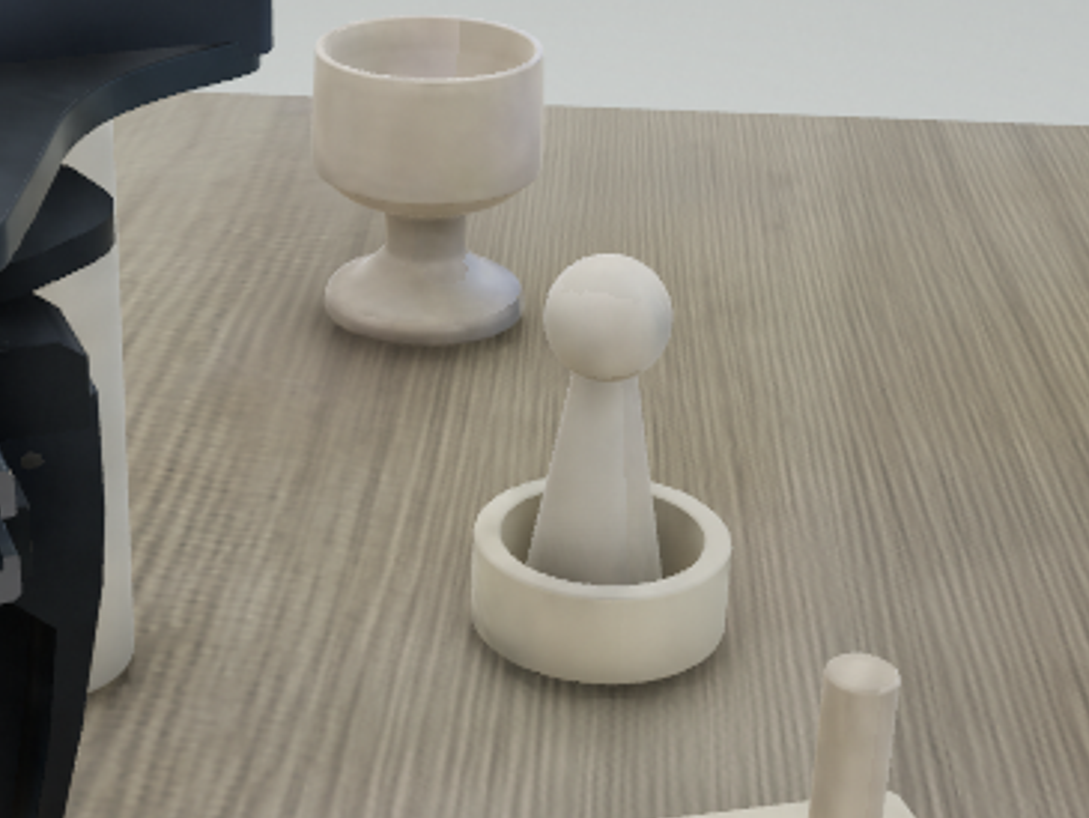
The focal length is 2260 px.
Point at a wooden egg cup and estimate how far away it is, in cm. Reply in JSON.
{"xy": [457, 144], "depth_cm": 44.3}
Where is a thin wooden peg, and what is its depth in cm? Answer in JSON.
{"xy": [872, 709], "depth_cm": 26.6}
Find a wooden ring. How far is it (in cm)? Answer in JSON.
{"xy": [565, 628], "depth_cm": 34.7}
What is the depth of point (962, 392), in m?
0.449
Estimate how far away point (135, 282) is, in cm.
49.5
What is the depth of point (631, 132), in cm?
59.0
